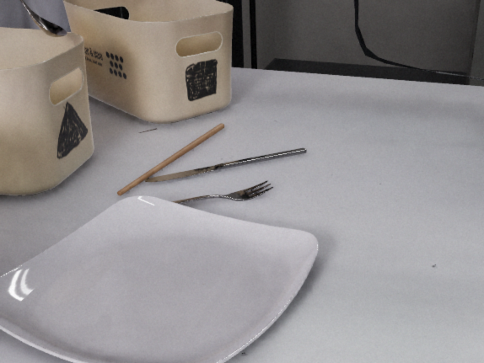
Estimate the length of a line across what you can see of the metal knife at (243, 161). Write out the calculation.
Real size ~ 20.7 cm
Edge pixels: (146, 181), (305, 149)
Size in the image = sqrt((305 - 146)**2 + (181 - 149)**2) = 162 px
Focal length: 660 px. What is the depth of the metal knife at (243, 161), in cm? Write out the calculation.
Depth = focal length * real size / size in the image = 660 * 20.7 / 162 = 84.3 cm
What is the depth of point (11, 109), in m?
0.67
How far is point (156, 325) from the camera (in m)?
0.53
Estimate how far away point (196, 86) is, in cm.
92.9
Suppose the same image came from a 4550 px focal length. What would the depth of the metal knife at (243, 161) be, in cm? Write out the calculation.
Depth = focal length * real size / size in the image = 4550 * 20.7 / 162 = 581.4 cm
